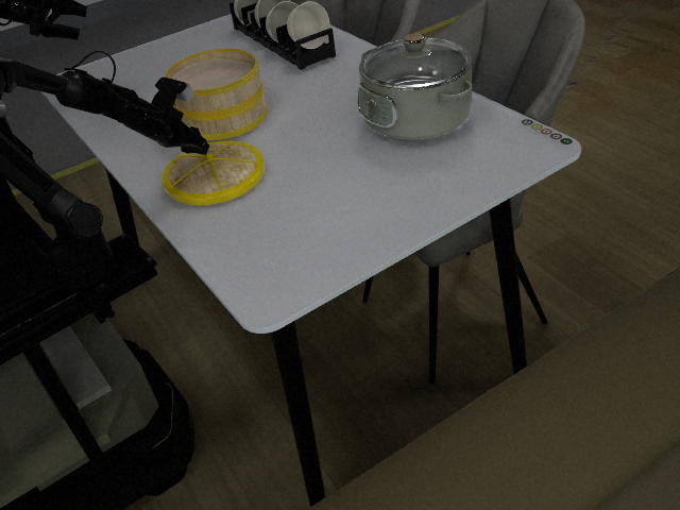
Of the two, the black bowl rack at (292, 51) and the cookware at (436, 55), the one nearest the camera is the cookware.
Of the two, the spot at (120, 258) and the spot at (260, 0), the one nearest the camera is the spot at (120, 258).
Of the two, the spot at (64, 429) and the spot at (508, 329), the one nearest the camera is the spot at (64, 429).
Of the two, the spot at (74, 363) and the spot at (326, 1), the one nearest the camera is the spot at (74, 363).
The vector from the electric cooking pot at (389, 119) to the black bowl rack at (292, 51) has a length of 0.52 metres.
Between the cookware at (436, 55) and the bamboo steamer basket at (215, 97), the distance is 0.48 metres.
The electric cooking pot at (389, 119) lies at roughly 1.39 metres from the camera.
